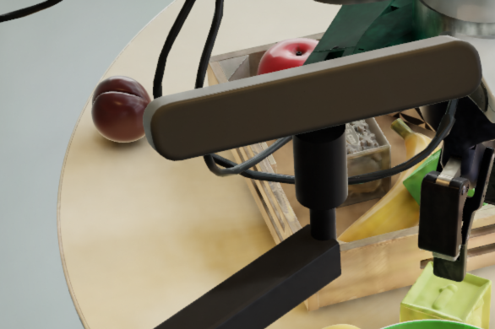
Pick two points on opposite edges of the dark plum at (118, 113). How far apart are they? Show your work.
True size ≈ 5.7 cm
Edge pixels: (114, 141), (125, 75)
Size in the image = √((125 - 114)² + (141 - 75)²) = 67 px
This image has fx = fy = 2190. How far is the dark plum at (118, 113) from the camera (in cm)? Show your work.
Distance = focal length · true size / size in the image = 2190 · 5.7 / 67 = 186.3 cm
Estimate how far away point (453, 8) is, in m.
1.359
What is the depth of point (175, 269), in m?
1.770
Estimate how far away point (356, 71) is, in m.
1.115
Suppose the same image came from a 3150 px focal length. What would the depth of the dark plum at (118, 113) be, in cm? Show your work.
Distance = focal length · true size / size in the image = 3150 · 5.7 / 67 = 268.0 cm
